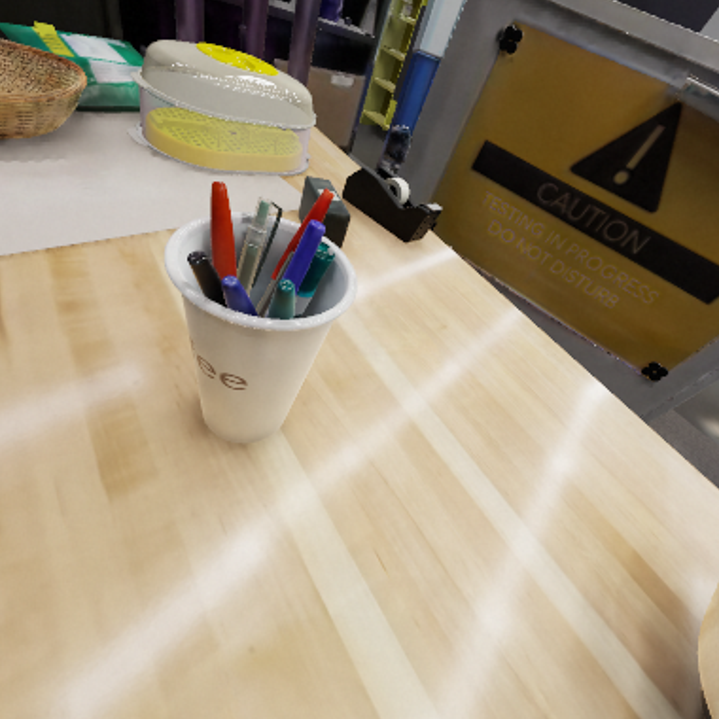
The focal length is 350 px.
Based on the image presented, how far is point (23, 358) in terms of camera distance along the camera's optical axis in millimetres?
243

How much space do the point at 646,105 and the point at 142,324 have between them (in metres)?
1.149

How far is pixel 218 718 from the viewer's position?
16.9cm

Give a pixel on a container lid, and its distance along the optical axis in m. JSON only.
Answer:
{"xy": [224, 74], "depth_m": 0.417}

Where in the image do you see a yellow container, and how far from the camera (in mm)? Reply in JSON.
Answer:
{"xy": [241, 152], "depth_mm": 476}

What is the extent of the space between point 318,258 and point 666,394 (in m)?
1.280

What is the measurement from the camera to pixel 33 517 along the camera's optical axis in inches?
7.62

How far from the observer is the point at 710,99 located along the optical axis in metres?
0.714

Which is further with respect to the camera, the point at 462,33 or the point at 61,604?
the point at 462,33

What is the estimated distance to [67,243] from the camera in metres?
0.316

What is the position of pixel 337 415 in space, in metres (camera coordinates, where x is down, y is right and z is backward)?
(0.042, -0.016, -0.289)

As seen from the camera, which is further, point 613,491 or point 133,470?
point 613,491

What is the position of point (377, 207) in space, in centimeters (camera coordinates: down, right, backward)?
(-23.6, 2.9, -51.8)

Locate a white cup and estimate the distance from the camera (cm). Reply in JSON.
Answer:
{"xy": [237, 383], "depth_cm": 18.8}

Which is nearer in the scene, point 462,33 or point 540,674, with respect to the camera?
point 540,674

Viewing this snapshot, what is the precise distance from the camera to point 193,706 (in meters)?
0.169

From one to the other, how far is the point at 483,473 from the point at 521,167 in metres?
1.046

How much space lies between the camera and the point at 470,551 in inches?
9.89

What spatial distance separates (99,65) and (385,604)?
713mm

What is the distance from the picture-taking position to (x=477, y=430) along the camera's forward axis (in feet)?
1.066
